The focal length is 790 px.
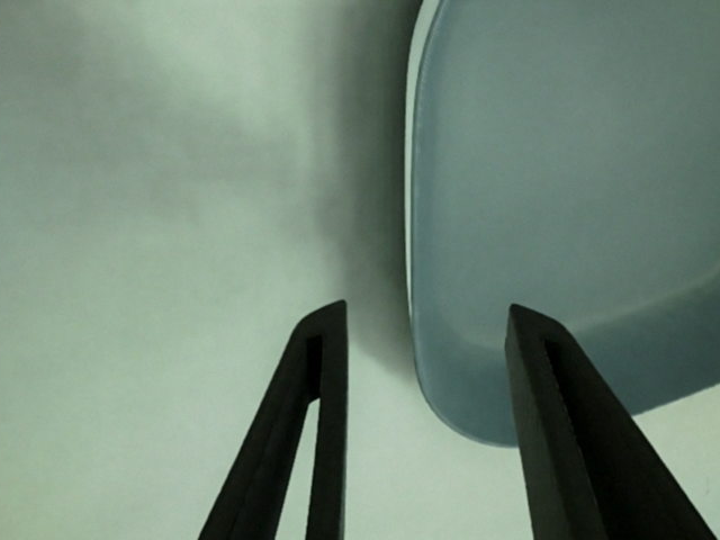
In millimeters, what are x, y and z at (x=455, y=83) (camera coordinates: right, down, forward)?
(18, -36, 151)

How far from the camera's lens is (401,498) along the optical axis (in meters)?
0.21

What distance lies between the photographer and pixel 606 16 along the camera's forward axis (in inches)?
6.20

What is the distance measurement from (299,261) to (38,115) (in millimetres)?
57

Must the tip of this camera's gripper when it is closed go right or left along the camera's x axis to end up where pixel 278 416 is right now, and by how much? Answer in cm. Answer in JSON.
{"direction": "left", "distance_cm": 2.1}

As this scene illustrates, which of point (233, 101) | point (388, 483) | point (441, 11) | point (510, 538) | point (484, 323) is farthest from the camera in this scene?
point (510, 538)

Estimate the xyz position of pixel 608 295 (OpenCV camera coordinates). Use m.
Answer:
(0.063, 0.006, 0.201)

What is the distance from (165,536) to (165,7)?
0.12 m

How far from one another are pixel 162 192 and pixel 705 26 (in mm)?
119

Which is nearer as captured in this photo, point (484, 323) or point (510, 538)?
point (484, 323)

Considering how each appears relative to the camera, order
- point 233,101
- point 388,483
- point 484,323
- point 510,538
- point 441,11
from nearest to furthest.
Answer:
point 441,11 → point 233,101 → point 484,323 → point 388,483 → point 510,538

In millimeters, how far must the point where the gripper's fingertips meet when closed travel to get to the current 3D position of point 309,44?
56

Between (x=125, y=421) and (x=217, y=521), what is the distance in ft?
0.30

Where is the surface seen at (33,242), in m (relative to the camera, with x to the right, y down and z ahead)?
(-0.057, -0.005, 0.137)

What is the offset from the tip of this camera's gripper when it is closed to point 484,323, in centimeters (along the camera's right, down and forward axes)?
(1.9, 0.2, 6.5)

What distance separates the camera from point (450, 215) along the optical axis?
16.7 centimetres

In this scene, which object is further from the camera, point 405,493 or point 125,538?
point 405,493

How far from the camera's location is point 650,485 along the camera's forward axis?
86 mm

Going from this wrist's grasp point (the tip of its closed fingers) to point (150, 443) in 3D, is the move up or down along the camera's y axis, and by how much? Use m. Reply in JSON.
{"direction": "down", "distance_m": 0.027}

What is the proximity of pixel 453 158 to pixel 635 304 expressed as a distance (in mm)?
77

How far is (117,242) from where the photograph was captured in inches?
5.66

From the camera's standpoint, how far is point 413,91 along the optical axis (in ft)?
0.42

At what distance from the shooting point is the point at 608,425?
0.10 metres

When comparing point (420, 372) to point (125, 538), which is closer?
point (420, 372)

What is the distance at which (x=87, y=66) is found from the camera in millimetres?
126

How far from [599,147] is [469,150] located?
0.110 feet

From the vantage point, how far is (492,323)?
7.45 inches
